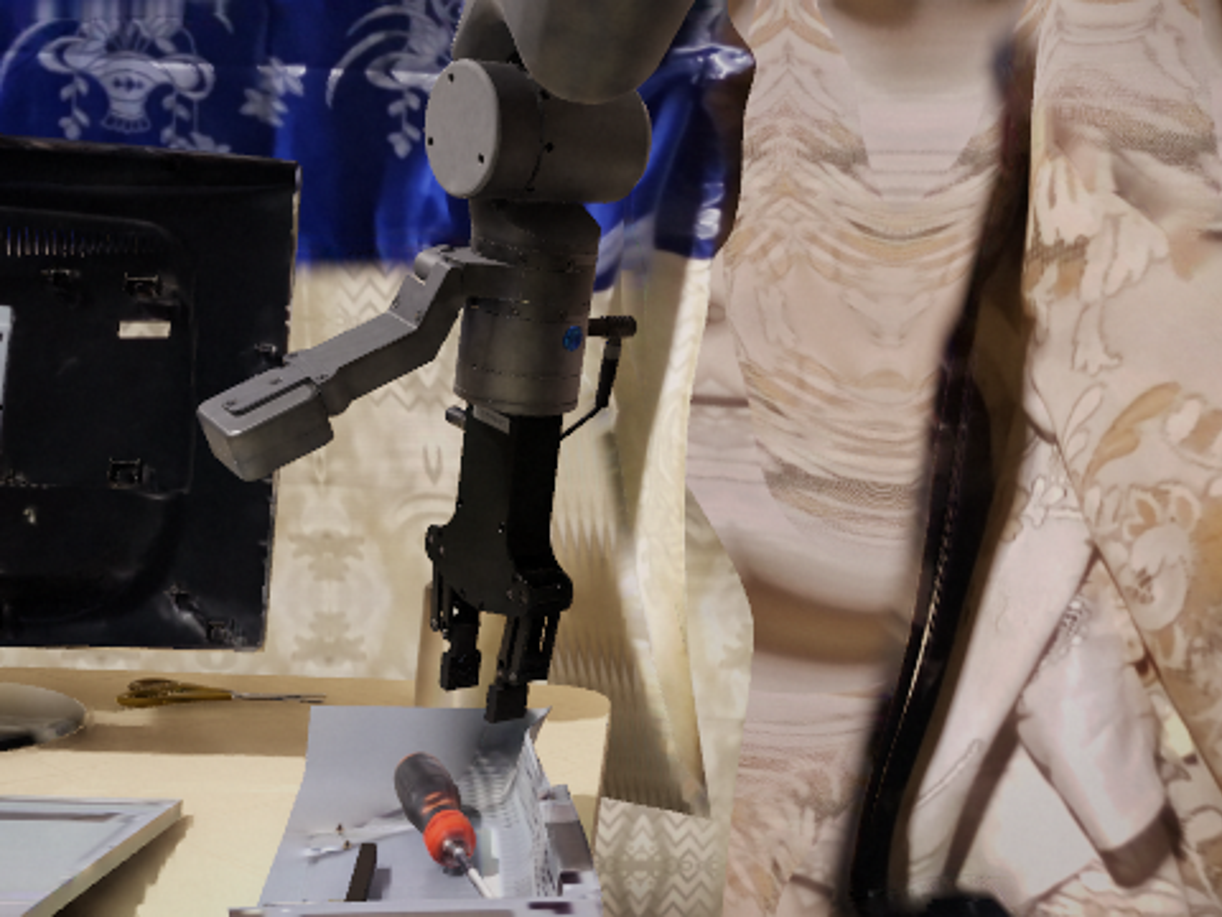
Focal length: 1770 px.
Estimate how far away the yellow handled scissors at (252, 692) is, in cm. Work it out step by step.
Physical size ~ 13.0 cm
Opposite edges: (120, 692), (325, 692)
Size in the image = 325 - 120 = 205 px
Depth = focal length * physical size / size in the image = 1770 * 13.0 / 205 = 112.2 cm
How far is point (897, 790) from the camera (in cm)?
142.0
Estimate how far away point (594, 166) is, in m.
0.770
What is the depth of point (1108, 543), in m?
1.288
